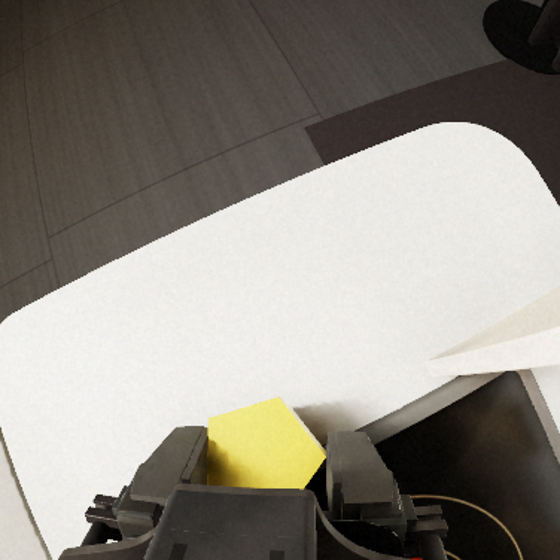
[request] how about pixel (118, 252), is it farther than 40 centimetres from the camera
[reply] yes
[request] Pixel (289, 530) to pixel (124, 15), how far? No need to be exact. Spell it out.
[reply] one hundred twenty-two centimetres
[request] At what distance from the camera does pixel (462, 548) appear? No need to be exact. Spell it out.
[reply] fifteen centimetres
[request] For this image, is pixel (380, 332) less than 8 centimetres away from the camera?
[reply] no
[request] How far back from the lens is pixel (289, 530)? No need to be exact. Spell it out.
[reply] seven centimetres
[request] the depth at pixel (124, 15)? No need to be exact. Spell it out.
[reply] ninety-six centimetres
